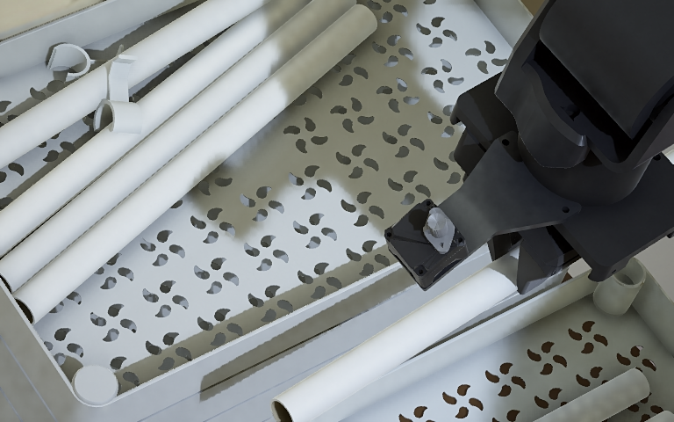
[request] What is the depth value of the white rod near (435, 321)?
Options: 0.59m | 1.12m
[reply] 1.12m
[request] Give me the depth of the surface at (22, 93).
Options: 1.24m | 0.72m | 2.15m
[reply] 1.24m
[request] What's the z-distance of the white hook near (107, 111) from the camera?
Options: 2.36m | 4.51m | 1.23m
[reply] 1.23m
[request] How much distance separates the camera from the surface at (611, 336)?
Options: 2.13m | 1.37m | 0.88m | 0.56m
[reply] 1.37m
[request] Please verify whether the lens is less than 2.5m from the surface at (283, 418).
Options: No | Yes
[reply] Yes
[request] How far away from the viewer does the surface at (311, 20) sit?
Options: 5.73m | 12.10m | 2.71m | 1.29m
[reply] 1.29m
